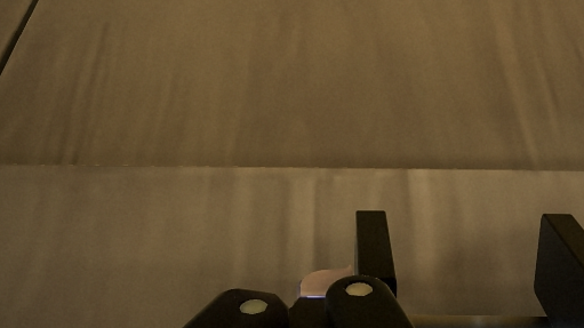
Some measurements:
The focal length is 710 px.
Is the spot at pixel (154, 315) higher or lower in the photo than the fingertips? lower
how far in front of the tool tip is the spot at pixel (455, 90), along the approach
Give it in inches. 9.0
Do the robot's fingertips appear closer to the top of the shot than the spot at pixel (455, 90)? no
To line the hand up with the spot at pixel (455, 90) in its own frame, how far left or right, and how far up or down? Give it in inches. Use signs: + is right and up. (1.4, -0.5)
